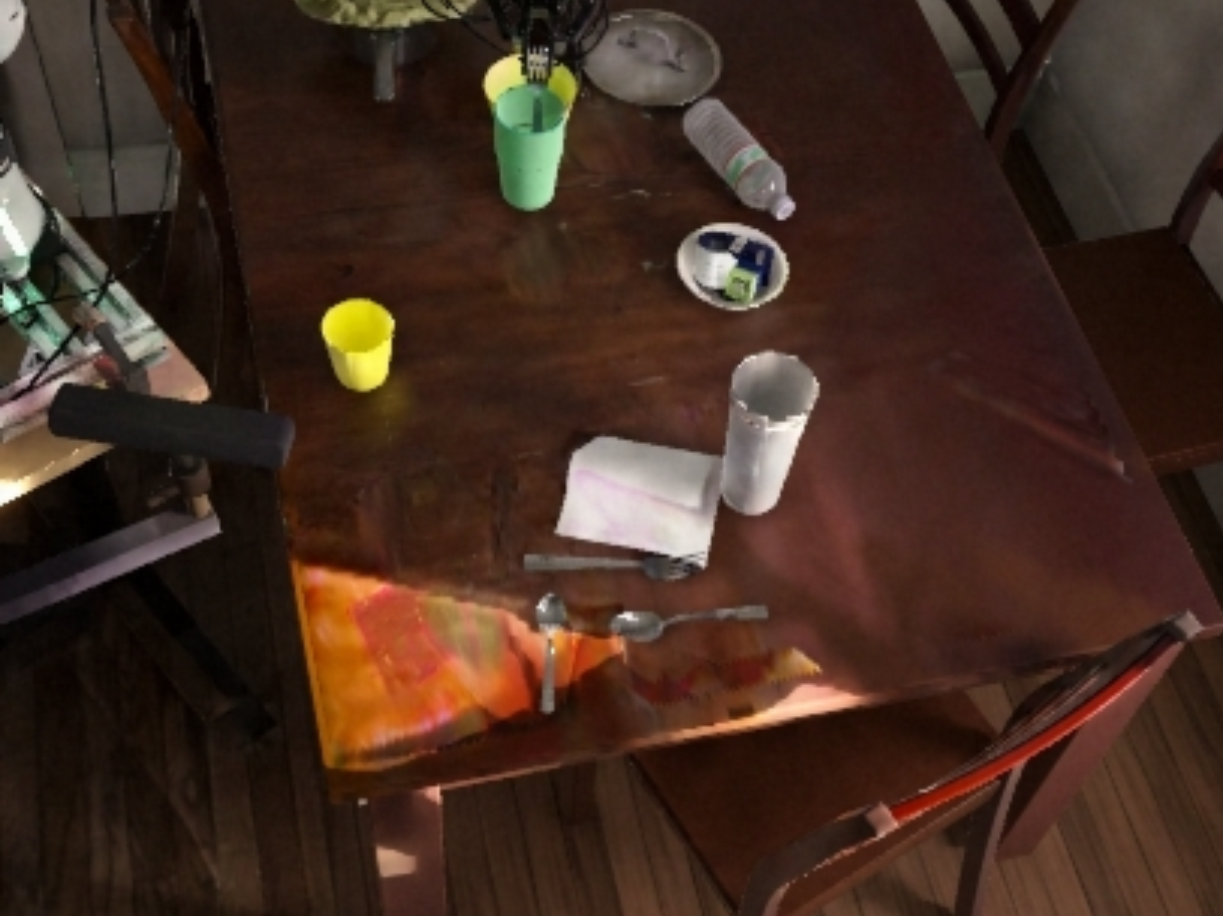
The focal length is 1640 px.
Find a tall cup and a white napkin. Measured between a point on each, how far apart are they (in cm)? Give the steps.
Tall cup: at (760, 447), depth ≈ 173.6 cm
White napkin: at (625, 474), depth ≈ 185.9 cm
Difference across the image ≈ 15.7 cm
Depth difference = 185.9 - 173.6 = 12.3 cm
Total distance = √(difference across the image² + depth difference²) = √(15.7² + 12.3²) = 19.9 cm
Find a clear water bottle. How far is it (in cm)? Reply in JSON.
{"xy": [742, 176], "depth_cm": 208.4}
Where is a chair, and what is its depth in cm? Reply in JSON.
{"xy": [766, 806], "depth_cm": 198.4}
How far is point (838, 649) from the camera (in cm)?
177.7
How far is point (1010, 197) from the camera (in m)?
2.202
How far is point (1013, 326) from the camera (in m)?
2.073
